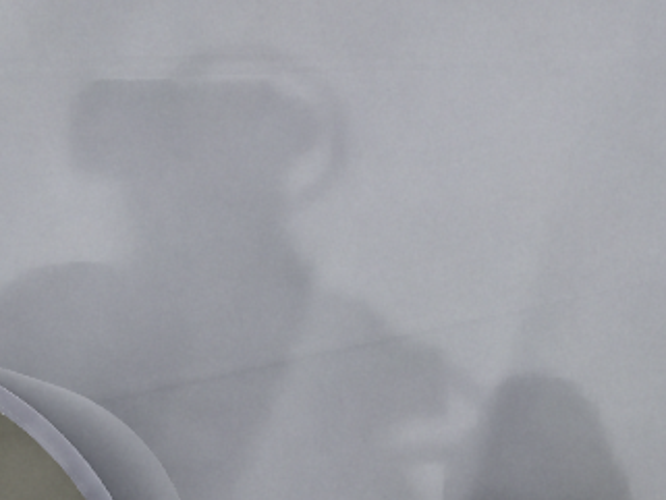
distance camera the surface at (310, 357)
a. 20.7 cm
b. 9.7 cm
a
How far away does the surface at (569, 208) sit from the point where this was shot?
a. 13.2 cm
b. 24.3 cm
b
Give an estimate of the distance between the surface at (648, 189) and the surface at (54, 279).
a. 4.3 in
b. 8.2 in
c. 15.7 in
b
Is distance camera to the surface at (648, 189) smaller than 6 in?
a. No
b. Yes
a
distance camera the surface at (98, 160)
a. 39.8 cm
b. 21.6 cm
b
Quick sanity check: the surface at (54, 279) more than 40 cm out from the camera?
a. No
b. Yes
a
